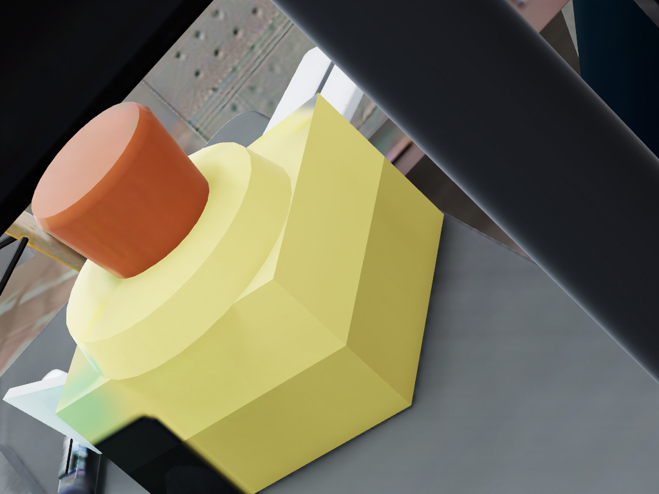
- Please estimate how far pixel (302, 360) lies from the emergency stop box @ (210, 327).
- about 2.5 cm
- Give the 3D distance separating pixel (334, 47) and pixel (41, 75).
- about 59.6 cm
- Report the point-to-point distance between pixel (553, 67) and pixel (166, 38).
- about 60.0 cm
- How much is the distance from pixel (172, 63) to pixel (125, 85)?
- about 116.2 cm
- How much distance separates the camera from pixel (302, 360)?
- about 63.2 cm
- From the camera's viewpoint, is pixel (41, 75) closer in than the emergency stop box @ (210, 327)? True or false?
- false
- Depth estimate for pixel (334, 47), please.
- about 43.8 cm
